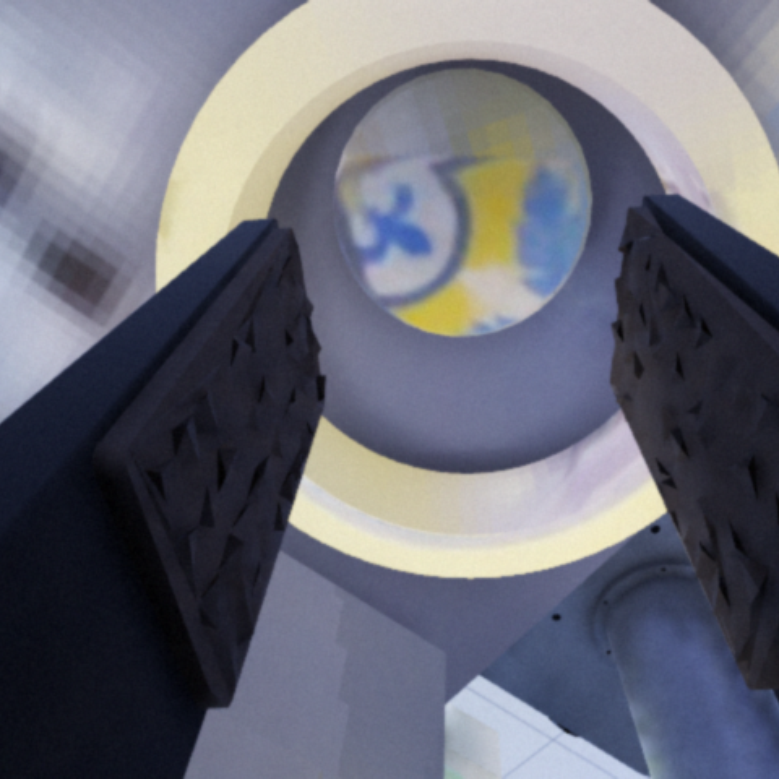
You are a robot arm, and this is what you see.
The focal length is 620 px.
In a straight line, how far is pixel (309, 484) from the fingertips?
0.051 m.

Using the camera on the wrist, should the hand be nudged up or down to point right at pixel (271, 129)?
Up.

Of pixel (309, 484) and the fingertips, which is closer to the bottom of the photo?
Pixel (309, 484).

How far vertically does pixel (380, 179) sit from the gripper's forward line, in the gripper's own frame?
0.009 m up.

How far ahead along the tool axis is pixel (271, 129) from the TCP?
0.023 m.

